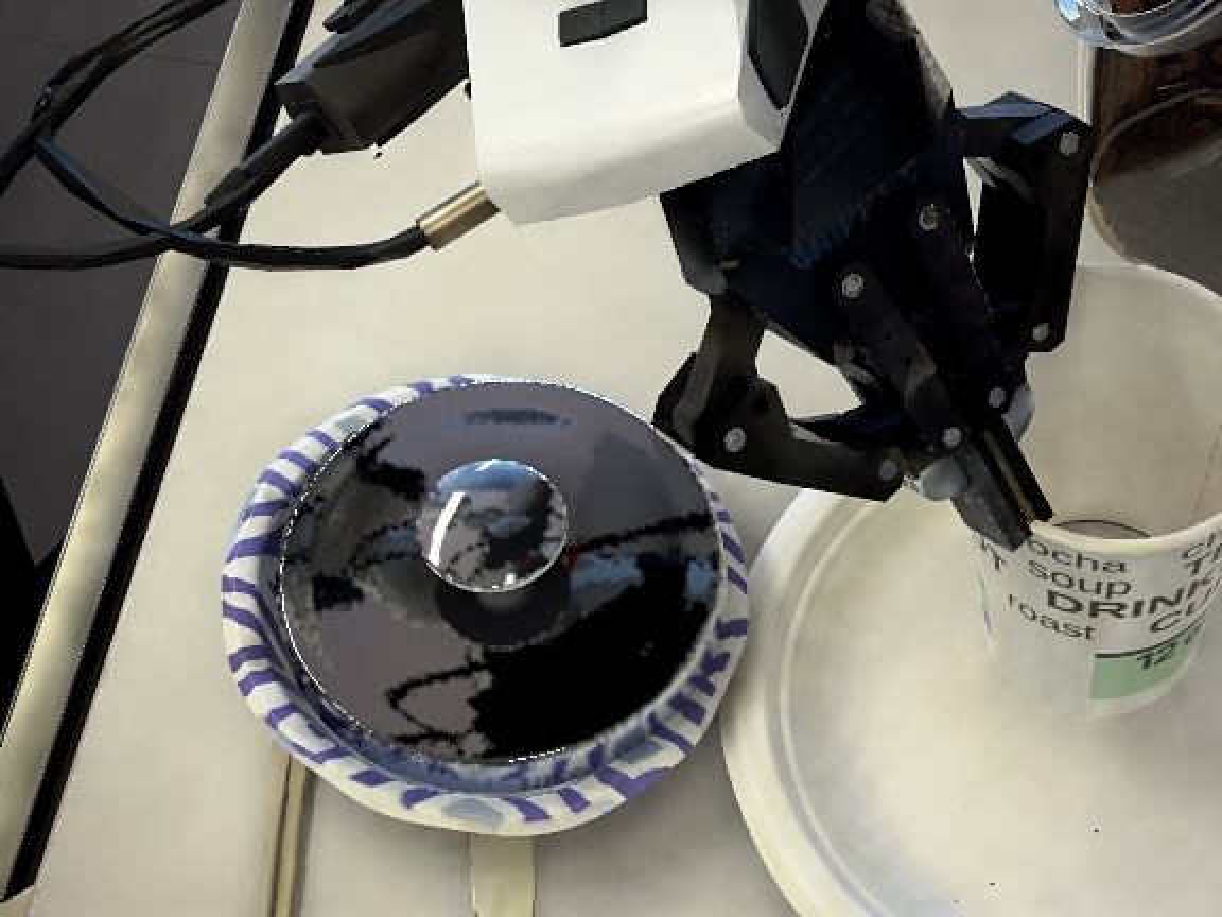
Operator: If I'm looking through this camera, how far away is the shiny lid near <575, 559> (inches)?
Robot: 41.6 inches from the camera.
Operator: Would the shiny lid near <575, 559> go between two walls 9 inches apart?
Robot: Yes
